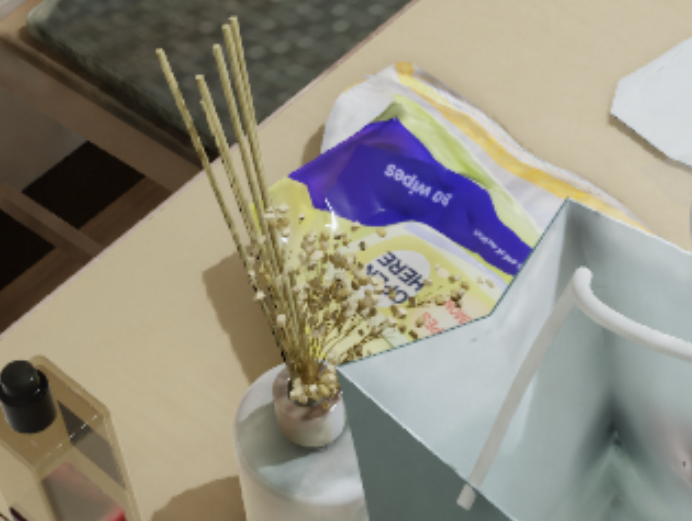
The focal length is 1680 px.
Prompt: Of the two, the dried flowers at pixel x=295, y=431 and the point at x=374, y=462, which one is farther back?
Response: dried flowers at pixel x=295, y=431

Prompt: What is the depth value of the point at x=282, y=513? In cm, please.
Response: 68.2

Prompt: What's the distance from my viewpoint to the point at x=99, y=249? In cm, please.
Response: 164.1

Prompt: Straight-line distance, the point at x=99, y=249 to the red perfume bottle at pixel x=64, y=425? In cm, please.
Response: 101.3

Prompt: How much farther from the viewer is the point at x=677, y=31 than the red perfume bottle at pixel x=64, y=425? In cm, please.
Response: 31.0

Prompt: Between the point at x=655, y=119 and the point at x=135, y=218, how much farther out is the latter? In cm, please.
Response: 102.6

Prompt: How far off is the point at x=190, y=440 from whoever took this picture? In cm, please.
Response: 78.4

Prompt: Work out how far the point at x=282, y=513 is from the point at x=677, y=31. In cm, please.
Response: 41.2

